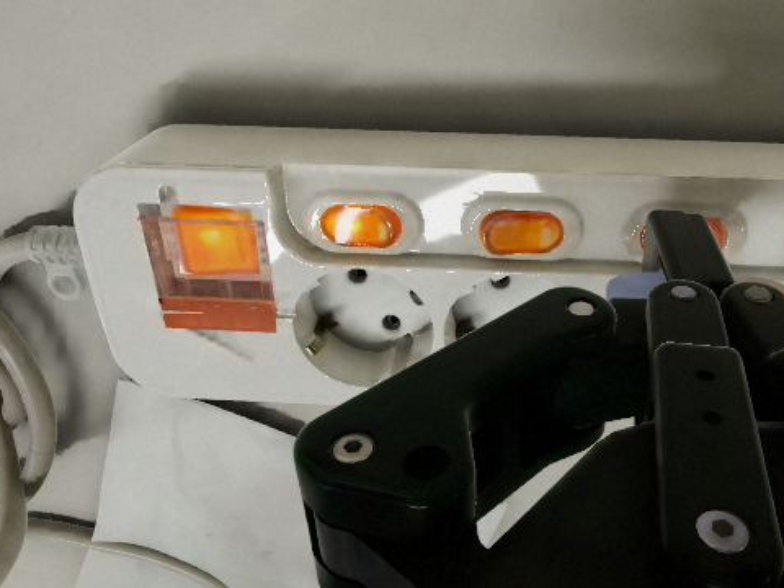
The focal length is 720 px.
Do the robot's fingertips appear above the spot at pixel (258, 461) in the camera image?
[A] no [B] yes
[B]
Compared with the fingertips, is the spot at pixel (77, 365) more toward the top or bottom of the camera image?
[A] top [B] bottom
[B]
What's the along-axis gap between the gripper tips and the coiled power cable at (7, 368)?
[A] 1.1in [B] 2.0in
[A]
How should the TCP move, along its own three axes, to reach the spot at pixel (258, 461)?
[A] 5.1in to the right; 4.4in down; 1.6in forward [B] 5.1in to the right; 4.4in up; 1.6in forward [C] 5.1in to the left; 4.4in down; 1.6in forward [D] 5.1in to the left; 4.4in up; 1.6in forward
[C]
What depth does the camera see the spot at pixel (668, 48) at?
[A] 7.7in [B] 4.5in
[A]
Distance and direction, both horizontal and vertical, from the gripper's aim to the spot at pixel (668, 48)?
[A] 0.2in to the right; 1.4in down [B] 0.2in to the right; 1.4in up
[B]
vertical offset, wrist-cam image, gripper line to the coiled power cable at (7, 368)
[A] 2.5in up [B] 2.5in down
[B]
